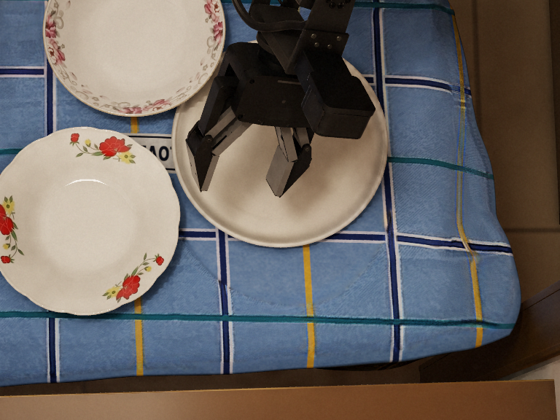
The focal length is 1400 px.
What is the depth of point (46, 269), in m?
1.322
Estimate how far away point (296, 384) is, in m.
2.080
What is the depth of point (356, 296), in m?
1.337
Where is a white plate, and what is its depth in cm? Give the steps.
Pixel: (87, 225)
Endpoints: (90, 126), (90, 314)
Span in pixels = 314 - 126 = 188 px
Actual span ≈ 18.0 cm
Distance from the camera = focal length * actual span / span in pixels = 1400 * 18.0 / 188 = 134.0 cm
